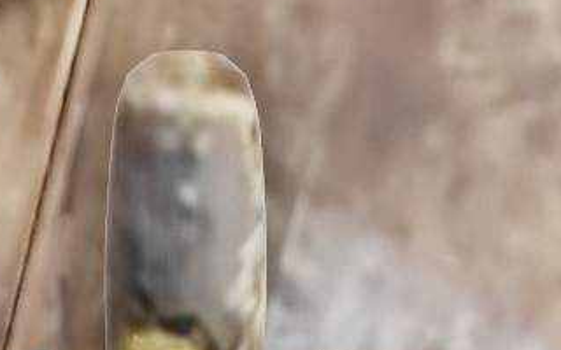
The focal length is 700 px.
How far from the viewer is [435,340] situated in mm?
157

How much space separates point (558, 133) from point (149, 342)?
0.317 feet

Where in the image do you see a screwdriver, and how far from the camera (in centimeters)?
[162, 174], 13.1 centimeters

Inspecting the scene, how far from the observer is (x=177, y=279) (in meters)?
0.130

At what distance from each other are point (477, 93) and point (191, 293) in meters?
0.077

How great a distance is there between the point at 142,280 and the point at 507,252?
0.260ft

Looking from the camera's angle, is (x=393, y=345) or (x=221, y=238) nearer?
(x=221, y=238)

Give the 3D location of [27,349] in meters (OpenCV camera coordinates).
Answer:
(-0.063, 0.043, 0.169)

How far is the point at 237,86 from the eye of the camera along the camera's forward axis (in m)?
0.139

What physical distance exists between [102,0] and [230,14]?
32 mm

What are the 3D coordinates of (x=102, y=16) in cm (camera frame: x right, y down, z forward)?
(-4.4, -3.9, 16.9)

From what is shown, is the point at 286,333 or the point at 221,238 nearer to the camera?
the point at 221,238

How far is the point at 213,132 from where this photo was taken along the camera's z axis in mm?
133

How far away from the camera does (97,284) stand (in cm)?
16.7

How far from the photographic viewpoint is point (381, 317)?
159 millimetres

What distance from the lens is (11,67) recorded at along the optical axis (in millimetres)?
171

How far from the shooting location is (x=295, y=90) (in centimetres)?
16.2
